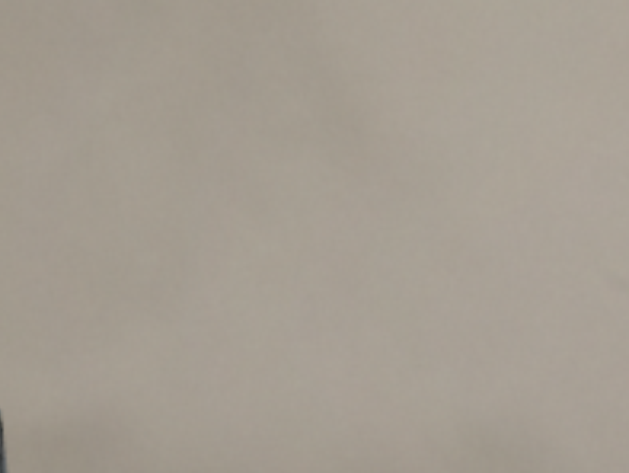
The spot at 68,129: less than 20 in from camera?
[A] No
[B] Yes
B
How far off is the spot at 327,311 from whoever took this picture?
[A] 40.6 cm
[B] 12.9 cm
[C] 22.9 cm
C
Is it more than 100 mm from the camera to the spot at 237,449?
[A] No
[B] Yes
B
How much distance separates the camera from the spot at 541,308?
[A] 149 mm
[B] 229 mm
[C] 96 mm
B
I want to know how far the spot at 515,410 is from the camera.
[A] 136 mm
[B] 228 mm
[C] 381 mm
B
